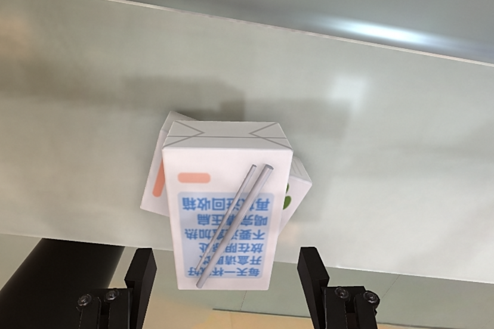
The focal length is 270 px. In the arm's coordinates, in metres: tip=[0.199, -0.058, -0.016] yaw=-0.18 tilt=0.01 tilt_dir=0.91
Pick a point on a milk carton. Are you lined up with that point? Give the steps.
Milk carton: at (234, 167)
Spot straight below the gripper: (225, 228)
Offset right in the image ≈ 0.004 m
Offset up in the image ≈ 0.038 m
Image right, in the arm's axes = (cos(yaw), sin(yaw)) = (cos(-0.18), sin(-0.18)) = (0.984, -0.179)
Image up, in the arm's axes = (-sin(yaw), cos(yaw)) = (0.179, 0.984)
Move = offset right × image right + offset up × image up = 0.004 × (0.984, -0.179) + 0.038 × (0.179, 0.984) = (0.011, 0.037) m
Target = tip + move = (0.199, -0.058) + (0.011, 0.037) = (0.210, -0.021) m
Length of the move = √(0.011² + 0.037²) = 0.039 m
Lined up (within 0.02 m)? 0.039 ≥ 0.02, so no
